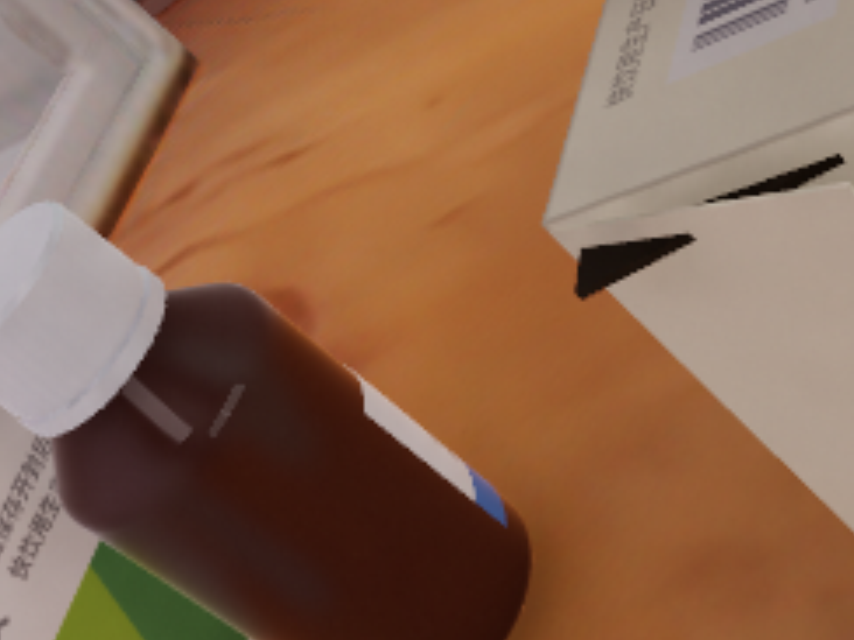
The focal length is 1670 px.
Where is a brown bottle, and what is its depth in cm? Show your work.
Position in the image: (428, 571)
Edge pixels: (220, 618), (388, 398)
Size in the image = sqrt((388 - 220)^2 + (618 - 398)^2) = 277 px
Real size ≈ 4.2 cm
Depth = focal length * real size / size in the image = 1670 * 4.2 / 277 = 25.3 cm
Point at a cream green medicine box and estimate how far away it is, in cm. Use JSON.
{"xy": [824, 64], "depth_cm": 12.6}
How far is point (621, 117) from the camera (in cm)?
14.1
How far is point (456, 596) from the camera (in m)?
0.257
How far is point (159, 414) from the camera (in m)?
0.231
